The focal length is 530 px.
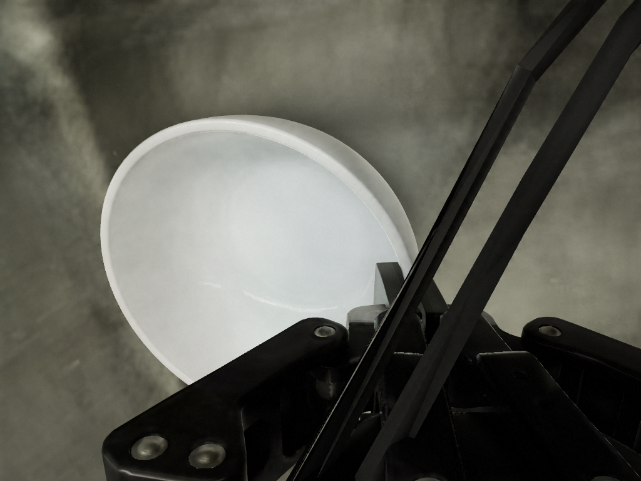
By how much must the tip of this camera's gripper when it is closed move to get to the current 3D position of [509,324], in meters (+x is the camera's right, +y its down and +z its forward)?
(0.051, 0.017, 0.039)

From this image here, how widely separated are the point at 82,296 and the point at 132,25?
0.13 m

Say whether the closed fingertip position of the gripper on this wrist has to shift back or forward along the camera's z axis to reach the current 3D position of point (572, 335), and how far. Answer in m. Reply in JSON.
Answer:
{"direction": "back", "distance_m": 0.054}

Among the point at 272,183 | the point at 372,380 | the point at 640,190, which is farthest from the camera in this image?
the point at 272,183

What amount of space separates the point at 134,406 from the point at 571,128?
0.27 m

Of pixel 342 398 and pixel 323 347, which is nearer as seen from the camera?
pixel 342 398

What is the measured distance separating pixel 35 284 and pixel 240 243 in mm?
95

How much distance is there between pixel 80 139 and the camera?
0.24 metres

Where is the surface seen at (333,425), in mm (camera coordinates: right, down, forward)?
(2, 30, 86)

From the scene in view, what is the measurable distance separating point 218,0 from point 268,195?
7.3 centimetres

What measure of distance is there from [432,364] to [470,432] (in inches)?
0.68

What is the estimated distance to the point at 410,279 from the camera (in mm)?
96

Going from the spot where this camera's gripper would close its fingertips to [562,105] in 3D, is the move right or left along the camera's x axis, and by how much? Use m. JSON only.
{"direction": "right", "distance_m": 0.052}

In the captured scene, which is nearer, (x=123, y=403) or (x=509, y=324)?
(x=509, y=324)

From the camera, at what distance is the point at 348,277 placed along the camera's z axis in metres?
0.21

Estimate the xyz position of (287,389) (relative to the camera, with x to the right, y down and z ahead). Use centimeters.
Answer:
(-0.8, 3.4, 12.0)

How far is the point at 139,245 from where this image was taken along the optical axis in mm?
206

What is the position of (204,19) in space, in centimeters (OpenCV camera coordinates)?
(-4.3, -8.1, 19.4)

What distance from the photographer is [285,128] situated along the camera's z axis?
15.0 cm

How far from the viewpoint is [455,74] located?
0.17 m

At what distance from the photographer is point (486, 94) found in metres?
0.17

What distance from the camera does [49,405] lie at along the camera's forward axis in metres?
0.24

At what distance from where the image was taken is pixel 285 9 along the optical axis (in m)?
0.18

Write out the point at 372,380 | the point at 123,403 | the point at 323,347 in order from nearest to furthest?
the point at 372,380
the point at 323,347
the point at 123,403

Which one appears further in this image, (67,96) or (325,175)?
(67,96)

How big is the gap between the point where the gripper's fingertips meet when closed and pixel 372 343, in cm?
8.5

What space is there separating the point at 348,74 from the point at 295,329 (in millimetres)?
103
